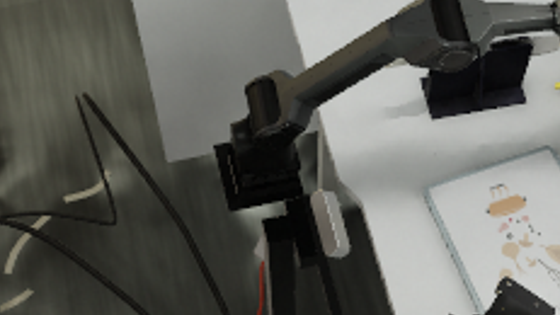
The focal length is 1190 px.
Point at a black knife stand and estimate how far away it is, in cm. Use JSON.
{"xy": [483, 76], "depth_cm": 185.2}
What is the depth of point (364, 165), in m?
1.865
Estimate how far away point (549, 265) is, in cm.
177.8
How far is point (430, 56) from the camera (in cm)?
156.2
